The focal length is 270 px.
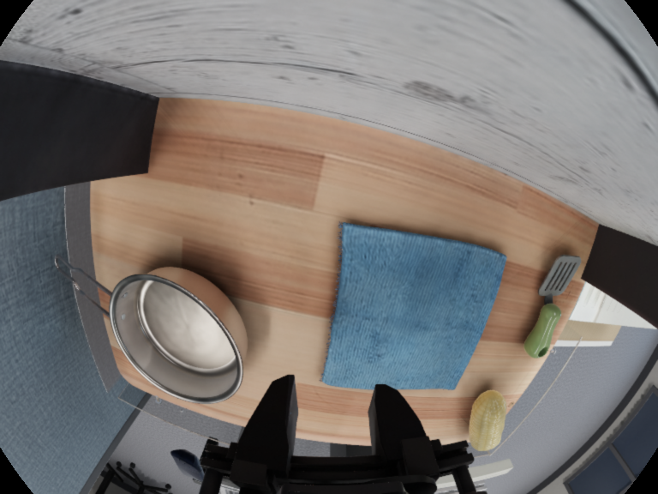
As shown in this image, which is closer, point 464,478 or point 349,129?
point 464,478

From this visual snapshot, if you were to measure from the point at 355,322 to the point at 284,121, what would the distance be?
0.384ft

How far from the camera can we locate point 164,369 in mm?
158

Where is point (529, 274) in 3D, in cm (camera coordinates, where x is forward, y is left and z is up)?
(14.7, -14.0, -1.9)

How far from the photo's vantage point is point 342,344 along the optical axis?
15.4cm

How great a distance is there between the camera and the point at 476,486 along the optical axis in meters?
0.276

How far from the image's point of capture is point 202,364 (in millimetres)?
168

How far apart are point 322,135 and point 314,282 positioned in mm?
79

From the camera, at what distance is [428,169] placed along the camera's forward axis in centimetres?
12.9

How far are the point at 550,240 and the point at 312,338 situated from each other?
17.7 centimetres

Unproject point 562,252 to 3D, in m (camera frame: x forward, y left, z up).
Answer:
(0.142, -0.172, -0.004)

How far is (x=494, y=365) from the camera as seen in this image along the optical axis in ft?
0.560

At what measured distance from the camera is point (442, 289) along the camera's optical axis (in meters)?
0.143

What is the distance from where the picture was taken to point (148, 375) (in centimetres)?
14.4

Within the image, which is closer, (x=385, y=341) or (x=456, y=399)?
(x=385, y=341)

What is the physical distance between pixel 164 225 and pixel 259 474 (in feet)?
0.459

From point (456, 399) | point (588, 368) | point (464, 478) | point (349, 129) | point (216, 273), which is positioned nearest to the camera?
point (464, 478)
